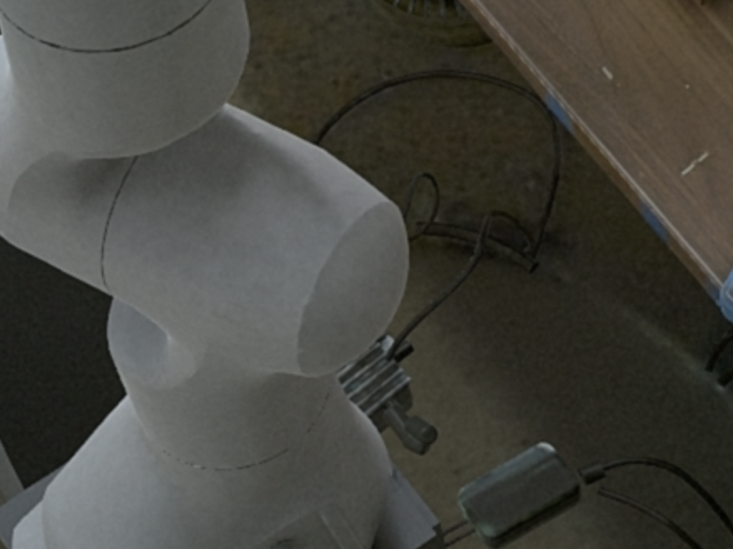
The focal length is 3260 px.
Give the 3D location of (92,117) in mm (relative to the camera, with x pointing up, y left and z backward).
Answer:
(70, 122, -1454)

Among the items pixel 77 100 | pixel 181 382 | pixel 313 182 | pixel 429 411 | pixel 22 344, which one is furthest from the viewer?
pixel 429 411

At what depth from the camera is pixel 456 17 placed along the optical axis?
9.954ft

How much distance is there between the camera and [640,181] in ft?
6.492

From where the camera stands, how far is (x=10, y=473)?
2.648m

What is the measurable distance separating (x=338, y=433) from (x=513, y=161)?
1.248m

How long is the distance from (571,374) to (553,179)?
200mm

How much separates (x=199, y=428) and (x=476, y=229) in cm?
130.3

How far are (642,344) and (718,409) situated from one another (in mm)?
95

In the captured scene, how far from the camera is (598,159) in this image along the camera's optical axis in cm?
200.9

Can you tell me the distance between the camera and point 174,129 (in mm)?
1467

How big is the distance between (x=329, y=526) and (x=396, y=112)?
4.231ft

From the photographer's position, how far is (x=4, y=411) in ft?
8.256

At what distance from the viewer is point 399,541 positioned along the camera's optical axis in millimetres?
1858

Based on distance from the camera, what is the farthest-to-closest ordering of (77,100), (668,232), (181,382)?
1. (668,232)
2. (181,382)
3. (77,100)

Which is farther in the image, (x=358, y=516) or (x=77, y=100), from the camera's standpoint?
(x=358, y=516)

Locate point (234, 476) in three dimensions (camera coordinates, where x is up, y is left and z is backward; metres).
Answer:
(-0.108, 0.071, -1.749)

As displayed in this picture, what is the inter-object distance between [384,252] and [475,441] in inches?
53.02

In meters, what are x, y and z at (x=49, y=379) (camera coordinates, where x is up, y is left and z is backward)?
(-0.081, 0.245, -2.521)

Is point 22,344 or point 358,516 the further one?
point 22,344

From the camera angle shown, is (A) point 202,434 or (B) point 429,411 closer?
(A) point 202,434

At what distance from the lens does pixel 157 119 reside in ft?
4.780

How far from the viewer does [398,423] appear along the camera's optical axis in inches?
98.48
